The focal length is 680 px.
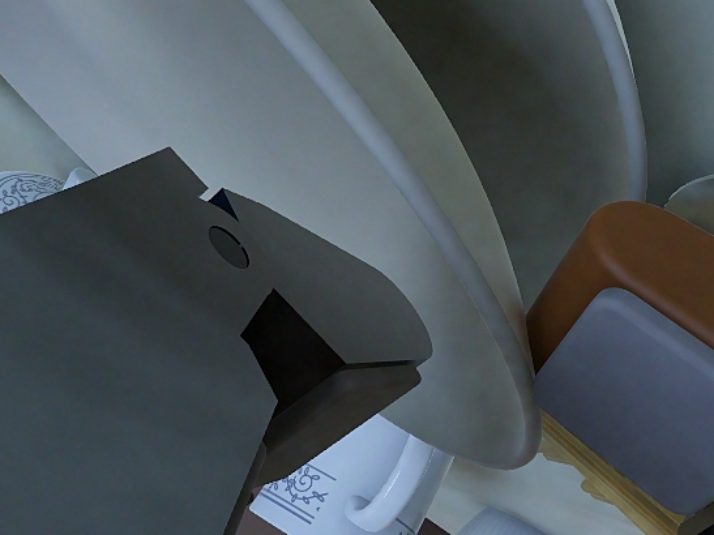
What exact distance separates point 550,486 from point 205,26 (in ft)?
1.186

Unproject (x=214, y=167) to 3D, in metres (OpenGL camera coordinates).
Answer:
(-0.044, 0.031, -0.208)

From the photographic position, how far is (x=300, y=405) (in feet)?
0.234

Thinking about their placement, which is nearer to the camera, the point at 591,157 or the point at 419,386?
the point at 591,157

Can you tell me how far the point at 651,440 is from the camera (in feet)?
0.260

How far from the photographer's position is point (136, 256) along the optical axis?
4.9cm

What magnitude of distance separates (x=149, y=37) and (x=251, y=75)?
4.2 cm

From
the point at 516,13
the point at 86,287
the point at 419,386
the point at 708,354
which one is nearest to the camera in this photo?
the point at 86,287

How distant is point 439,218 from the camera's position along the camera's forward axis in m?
0.067

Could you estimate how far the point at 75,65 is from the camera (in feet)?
0.673

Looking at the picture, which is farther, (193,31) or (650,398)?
(193,31)

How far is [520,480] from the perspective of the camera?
438mm

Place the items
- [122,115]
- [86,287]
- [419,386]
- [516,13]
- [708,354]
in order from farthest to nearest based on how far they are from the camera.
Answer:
[122,115]
[419,386]
[516,13]
[708,354]
[86,287]

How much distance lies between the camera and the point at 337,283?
8.1 centimetres

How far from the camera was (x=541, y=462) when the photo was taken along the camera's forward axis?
1.239 feet

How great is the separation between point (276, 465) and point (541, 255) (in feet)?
0.345

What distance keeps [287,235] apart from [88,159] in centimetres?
17.6

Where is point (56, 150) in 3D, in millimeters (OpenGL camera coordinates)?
(-163, 63, -363)

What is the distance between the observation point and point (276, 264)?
7.0 cm

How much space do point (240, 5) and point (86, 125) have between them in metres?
0.127

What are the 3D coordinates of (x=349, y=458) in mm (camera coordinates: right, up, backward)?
(-4, -90, -318)

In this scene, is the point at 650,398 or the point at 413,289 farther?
the point at 413,289

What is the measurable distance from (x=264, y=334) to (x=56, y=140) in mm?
323
